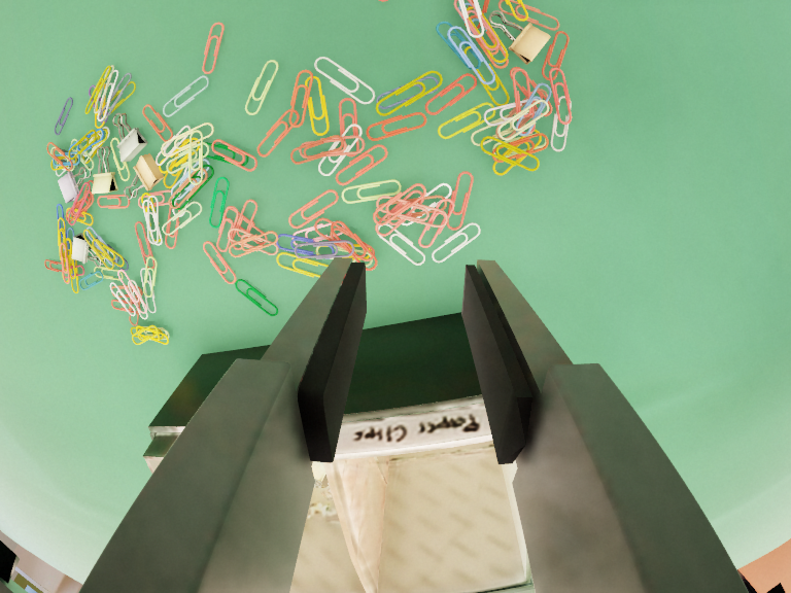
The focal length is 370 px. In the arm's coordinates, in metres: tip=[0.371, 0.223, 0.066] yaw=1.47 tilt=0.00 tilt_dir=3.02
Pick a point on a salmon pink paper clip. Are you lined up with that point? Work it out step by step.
Salmon pink paper clip: at (408, 205)
Going straight down, the gripper lands at: (411, 210)
Offset right in the image ~ -0.002 m
Offset up in the image ~ 0.003 m
Image right, in the arm's axes = (cos(yaw), sin(yaw)) = (cos(1.47), sin(1.47)) = (0.101, 0.995)
Image up, in the arm's axes = (-sin(yaw), cos(yaw)) = (-0.995, 0.101)
Move = offset right * image right + offset up * image up = -0.002 * (0.101, 0.995) + 0.003 * (-0.995, 0.101) = (-0.003, -0.002) m
Target = tip + move = (0.371, 0.223) + (-0.003, -0.002) = (0.368, 0.221) m
Length of the move = sqrt((-0.003)**2 + (-0.002)**2) = 0.004 m
Lined up (within 0.02 m)? 0.004 < 0.02, so yes
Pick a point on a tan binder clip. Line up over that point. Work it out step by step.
Tan binder clip: at (532, 43)
Going straight down, the gripper lands at: (411, 210)
Offset right in the image ~ 0.052 m
Offset up in the image ~ 0.080 m
Image right, in the arm's axes = (cos(yaw), sin(yaw)) = (cos(1.47), sin(1.47)) = (0.101, 0.995)
Image up, in the arm's axes = (-sin(yaw), cos(yaw)) = (-0.995, 0.101)
Move = offset right * image right + offset up * image up = 0.052 * (0.101, 0.995) + 0.080 * (-0.995, 0.101) = (-0.074, 0.060) m
Target = tip + move = (0.371, 0.223) + (-0.074, 0.060) = (0.297, 0.283) m
Length of the move = sqrt((-0.074)**2 + 0.060**2) = 0.095 m
Lined up before moving (within 0.02 m)? 0.095 >= 0.02, so no
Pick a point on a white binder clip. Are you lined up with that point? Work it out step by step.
White binder clip: at (136, 138)
Going straight down, the gripper lands at: (411, 210)
Offset right in the image ~ -0.143 m
Offset up in the image ~ 0.046 m
Image right, in the arm's axes = (cos(yaw), sin(yaw)) = (cos(1.47), sin(1.47)) = (0.101, 0.995)
Image up, in the arm's axes = (-sin(yaw), cos(yaw)) = (-0.995, 0.101)
Move = offset right * image right + offset up * image up = -0.143 * (0.101, 0.995) + 0.046 * (-0.995, 0.101) = (-0.060, -0.138) m
Target = tip + move = (0.371, 0.223) + (-0.060, -0.138) = (0.311, 0.085) m
Length of the move = sqrt((-0.060)**2 + (-0.138)**2) = 0.150 m
Lined up (within 0.02 m)? 0.150 >= 0.02, so no
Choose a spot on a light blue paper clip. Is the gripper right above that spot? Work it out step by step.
Light blue paper clip: at (480, 57)
Going straight down, the gripper lands at: (411, 210)
Offset right in the image ~ 0.029 m
Offset up in the image ~ 0.071 m
Image right, in the arm's axes = (cos(yaw), sin(yaw)) = (cos(1.47), sin(1.47)) = (0.101, 0.995)
Image up, in the arm's axes = (-sin(yaw), cos(yaw)) = (-0.995, 0.101)
Move = offset right * image right + offset up * image up = 0.029 * (0.101, 0.995) + 0.071 * (-0.995, 0.101) = (-0.068, 0.036) m
Target = tip + move = (0.371, 0.223) + (-0.068, 0.036) = (0.303, 0.259) m
Length of the move = sqrt((-0.068)**2 + 0.036**2) = 0.077 m
Lined up (within 0.02 m)? 0.077 >= 0.02, so no
